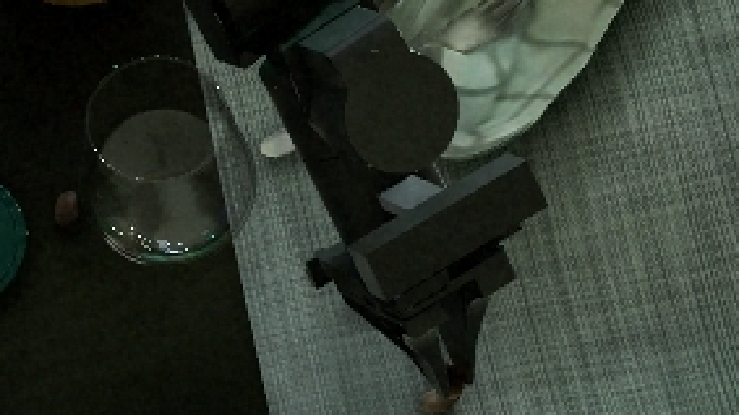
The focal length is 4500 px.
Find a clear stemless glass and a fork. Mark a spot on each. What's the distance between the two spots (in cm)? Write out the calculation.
Clear stemless glass: pixel (152, 181), depth ≈ 222.7 cm
Fork: pixel (471, 27), depth ≈ 237.3 cm
Offset across the image ≈ 17.7 cm
Depth offset = 237.3 − 222.7 = 14.6 cm
Total distance = √(offset across the image² + depth offset²) = √(17.7² + 14.6²) = 22.9 cm
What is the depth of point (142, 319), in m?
2.32
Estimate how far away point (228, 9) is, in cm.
210.1
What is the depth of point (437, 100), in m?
2.08
